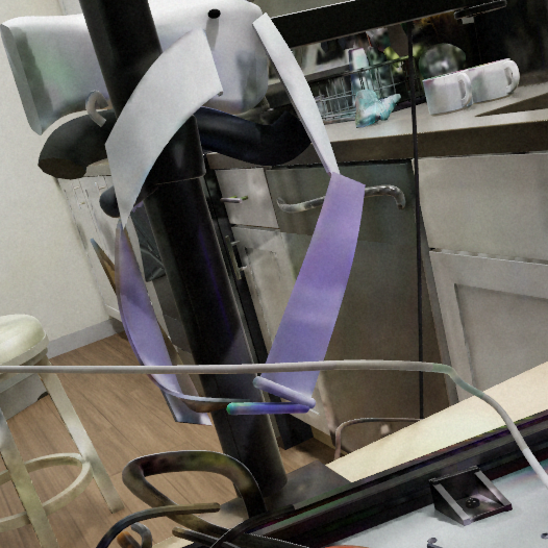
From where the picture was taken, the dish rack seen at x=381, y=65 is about 1.94 metres away.
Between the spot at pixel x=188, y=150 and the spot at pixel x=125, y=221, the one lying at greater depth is the spot at pixel x=188, y=150.
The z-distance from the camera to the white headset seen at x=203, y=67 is 0.41 metres.
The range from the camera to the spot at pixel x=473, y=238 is 1.32 metres.
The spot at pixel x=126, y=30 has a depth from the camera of 0.43 metres.
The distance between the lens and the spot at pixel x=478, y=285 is 1.35 metres.
